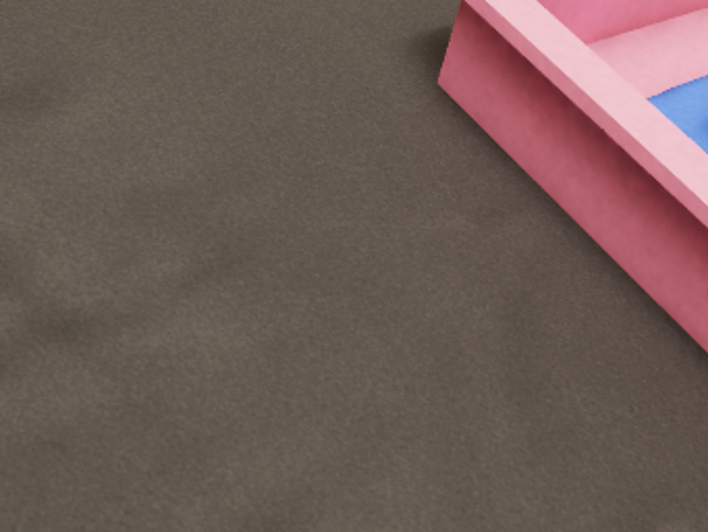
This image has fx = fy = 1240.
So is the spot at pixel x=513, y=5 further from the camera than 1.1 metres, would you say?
No.
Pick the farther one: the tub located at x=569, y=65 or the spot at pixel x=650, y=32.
The spot at pixel x=650, y=32.
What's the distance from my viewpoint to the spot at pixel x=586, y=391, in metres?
0.468 metres.
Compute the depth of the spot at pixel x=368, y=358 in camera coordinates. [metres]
0.460 metres.
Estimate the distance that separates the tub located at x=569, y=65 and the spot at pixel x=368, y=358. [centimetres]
14.5 centimetres.
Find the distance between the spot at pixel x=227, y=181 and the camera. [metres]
0.512 metres.
